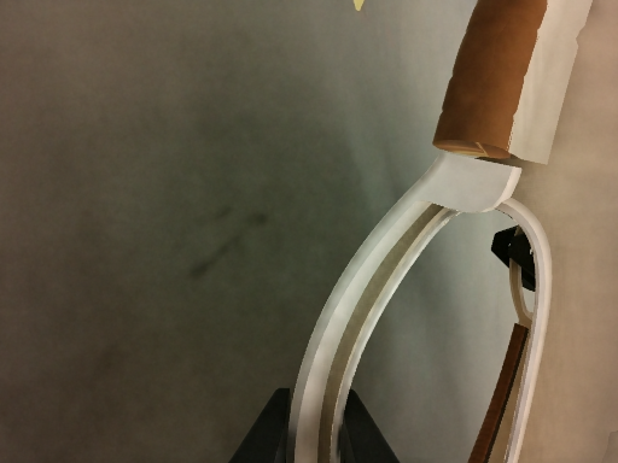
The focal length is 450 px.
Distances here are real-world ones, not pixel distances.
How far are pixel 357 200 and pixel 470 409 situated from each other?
0.346 m

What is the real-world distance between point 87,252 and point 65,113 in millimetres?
53

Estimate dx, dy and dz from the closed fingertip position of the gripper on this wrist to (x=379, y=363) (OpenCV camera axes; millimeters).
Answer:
(55, 64, 252)

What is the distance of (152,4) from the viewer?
21.5cm

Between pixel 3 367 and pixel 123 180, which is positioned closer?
pixel 3 367

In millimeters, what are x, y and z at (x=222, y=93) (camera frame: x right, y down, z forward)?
(-48, -77, 249)

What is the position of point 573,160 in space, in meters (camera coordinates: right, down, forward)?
(0.044, -0.012, 0.075)

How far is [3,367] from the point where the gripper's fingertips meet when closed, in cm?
9.9

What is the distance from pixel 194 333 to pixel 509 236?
25.0 cm

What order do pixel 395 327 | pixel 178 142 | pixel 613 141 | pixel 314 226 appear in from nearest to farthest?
pixel 613 141 < pixel 178 142 < pixel 314 226 < pixel 395 327

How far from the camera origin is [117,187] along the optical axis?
18.1 centimetres

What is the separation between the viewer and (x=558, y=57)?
7.8cm

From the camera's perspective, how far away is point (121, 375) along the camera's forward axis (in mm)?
169

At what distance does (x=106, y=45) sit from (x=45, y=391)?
13.8 centimetres

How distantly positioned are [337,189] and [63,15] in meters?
0.217

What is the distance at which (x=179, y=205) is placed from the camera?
0.682ft

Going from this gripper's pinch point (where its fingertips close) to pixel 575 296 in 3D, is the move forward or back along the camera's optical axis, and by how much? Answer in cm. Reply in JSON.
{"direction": "back", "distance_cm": 3.4}

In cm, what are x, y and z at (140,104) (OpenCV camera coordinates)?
(-7.5, -5.7, 19.9)

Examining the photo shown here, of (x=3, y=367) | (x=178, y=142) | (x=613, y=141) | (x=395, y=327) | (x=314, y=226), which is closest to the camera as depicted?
(x=613, y=141)

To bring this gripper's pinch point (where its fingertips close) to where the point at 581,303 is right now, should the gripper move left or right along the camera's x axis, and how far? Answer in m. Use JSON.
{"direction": "right", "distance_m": 0.043}

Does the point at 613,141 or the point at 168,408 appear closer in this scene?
the point at 613,141

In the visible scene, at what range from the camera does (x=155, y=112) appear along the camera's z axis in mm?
205

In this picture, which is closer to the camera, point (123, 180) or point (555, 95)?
point (555, 95)

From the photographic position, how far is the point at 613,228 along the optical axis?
7.2 cm

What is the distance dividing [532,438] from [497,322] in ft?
2.598

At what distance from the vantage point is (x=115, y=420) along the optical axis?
16.4 cm

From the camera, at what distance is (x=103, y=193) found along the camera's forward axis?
0.175 meters
